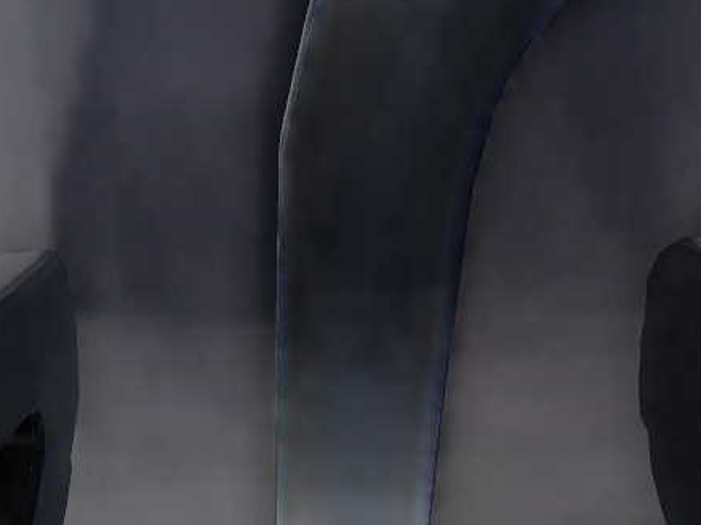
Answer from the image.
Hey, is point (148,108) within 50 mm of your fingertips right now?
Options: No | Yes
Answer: Yes
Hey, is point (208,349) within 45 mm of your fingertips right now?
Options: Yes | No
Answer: Yes
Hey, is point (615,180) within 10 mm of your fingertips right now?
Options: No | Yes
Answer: No
